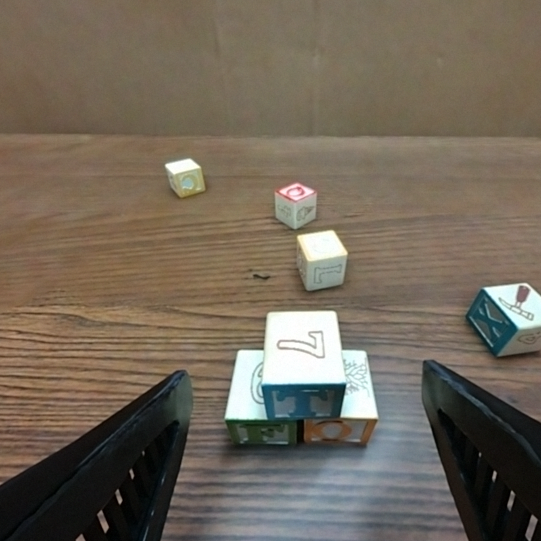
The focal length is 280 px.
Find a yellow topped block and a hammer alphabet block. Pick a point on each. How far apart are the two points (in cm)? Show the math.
Yellow topped block: pixel (327, 267), depth ≈ 19.5 cm
Hammer alphabet block: pixel (503, 310), depth ≈ 15.7 cm
Gap across the image ≈ 9.7 cm
Depth gap = 19.5 - 15.7 = 3.8 cm
Straight-line distance = sqrt(gap across the image^2 + depth gap^2) = sqrt(9.7^2 + 3.8^2) = 10.4 cm
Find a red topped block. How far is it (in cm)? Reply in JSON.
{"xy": [298, 196], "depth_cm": 25.8}
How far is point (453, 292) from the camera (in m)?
0.206
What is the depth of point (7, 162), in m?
0.386
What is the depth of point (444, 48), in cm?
42.2
